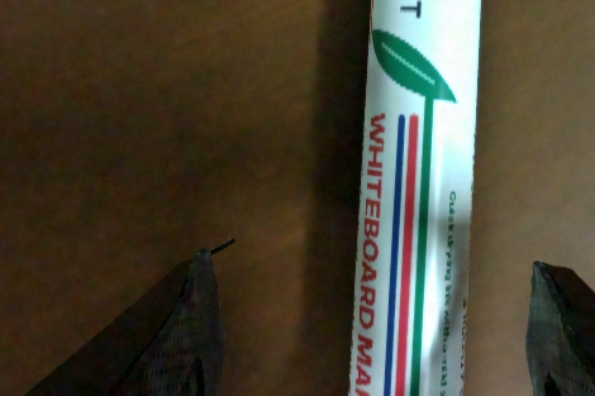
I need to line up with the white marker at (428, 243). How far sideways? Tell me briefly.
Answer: Estimate: 0.6 cm right.
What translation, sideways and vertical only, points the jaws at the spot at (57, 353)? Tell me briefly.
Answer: It needs 4.9 cm left and 2.0 cm down.
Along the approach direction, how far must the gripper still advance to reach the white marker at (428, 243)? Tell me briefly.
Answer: Around 0.6 cm forward.
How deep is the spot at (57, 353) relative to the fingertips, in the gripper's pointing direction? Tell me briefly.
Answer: 0.9 cm in the pointing direction.
